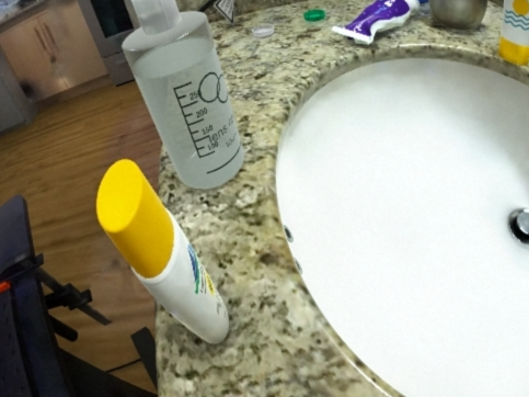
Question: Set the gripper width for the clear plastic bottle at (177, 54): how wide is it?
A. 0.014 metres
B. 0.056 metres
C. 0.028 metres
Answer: B

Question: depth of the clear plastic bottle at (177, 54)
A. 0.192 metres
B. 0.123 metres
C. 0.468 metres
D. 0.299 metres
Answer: A

